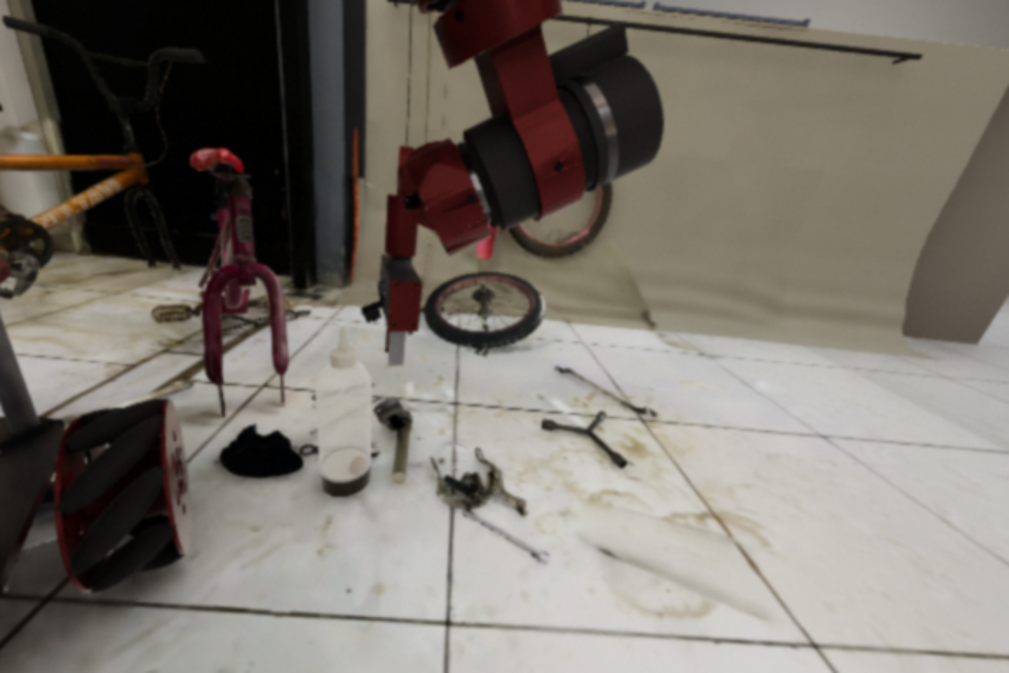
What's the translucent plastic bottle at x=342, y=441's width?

About 70 millimetres

